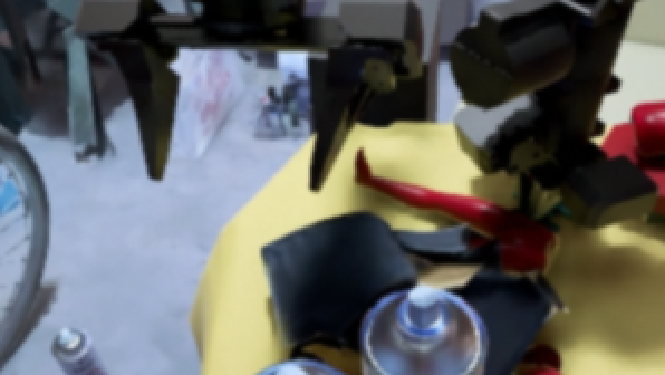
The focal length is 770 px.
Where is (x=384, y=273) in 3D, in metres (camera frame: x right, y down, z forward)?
(0.039, 0.066, 0.582)

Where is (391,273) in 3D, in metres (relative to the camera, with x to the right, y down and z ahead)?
(0.044, 0.065, 0.581)

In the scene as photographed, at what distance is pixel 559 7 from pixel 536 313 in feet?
0.69

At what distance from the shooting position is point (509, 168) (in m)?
0.57

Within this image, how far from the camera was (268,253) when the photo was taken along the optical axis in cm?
62.4

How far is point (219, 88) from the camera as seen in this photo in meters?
1.93

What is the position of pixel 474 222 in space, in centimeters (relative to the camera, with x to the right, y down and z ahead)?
(11.9, 3.0, 65.7)

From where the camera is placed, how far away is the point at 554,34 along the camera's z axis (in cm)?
51.5

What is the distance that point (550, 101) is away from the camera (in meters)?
0.57

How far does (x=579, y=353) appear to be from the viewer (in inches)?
23.07

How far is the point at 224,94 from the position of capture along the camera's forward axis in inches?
77.44

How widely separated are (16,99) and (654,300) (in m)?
1.85

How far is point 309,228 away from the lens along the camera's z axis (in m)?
0.63

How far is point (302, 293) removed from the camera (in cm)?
59.3

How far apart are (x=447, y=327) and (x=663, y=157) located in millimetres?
364

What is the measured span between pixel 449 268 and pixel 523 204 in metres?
0.14
